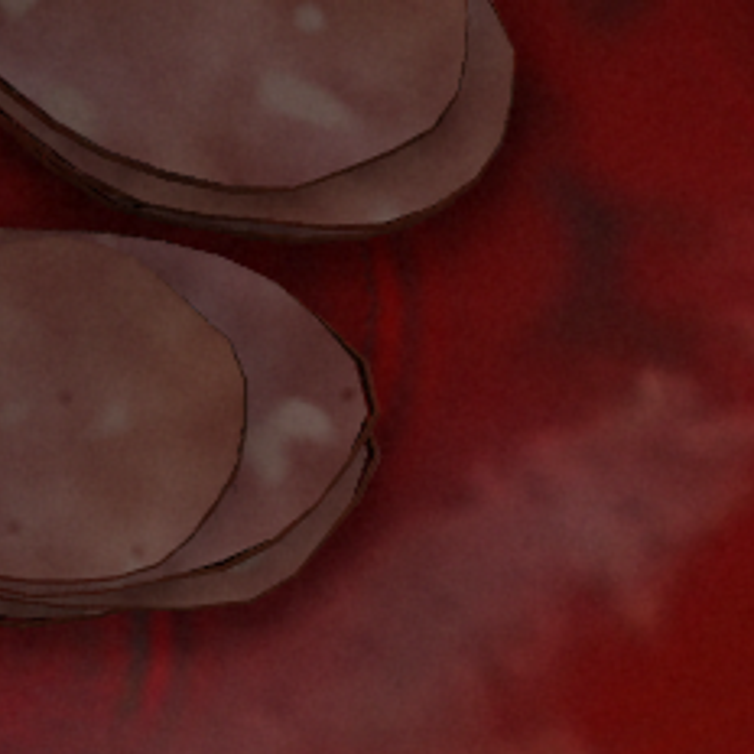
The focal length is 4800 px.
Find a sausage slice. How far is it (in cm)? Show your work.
Location: (310, 411)
Opposite edges: (27, 597), (118, 234)
Size in pixels = sqrt((118 - 27)**2 + (597 - 234)**2) = 374 px
True size ~ 4.2 cm
Distance = focal length * true size / size in pixels = 4800 * 4.2 / 374 = 53.9 cm
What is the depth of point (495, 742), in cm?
52.2
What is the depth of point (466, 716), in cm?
52.3
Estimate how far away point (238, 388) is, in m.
0.518
